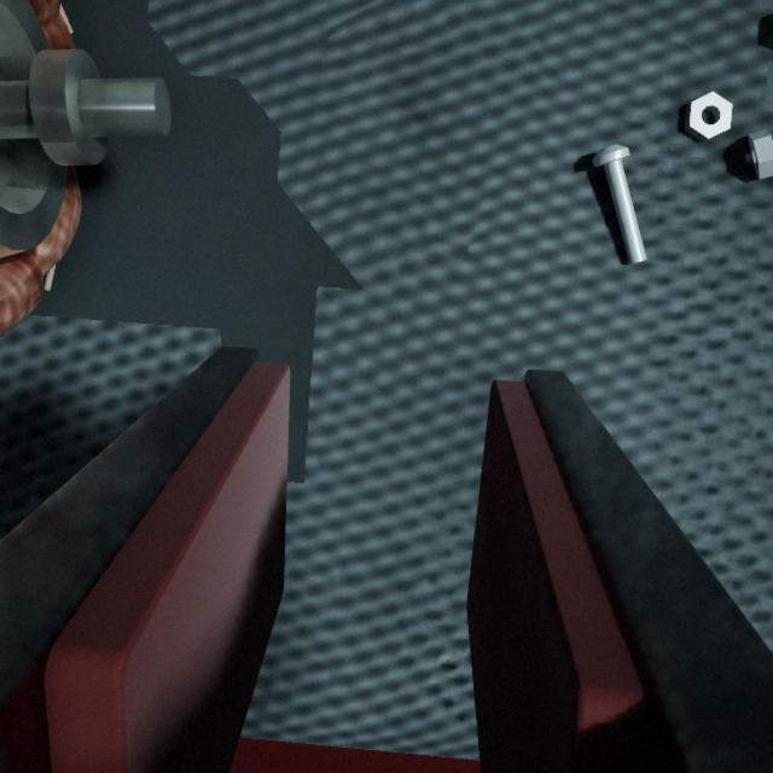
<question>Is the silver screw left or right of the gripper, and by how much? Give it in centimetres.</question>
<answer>It's 3.9 cm right.</answer>
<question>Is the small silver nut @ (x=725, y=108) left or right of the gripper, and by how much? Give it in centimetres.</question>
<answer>It's 5.9 cm right.</answer>
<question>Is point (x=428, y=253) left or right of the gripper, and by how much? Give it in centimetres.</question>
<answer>It's 0.4 cm right.</answer>
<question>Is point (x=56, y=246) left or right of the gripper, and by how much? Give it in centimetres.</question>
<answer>It's 6.1 cm left.</answer>
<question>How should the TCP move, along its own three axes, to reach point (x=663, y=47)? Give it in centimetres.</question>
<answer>Move the gripper 4.8 cm right, 4.6 cm up and 9.8 cm forward.</answer>
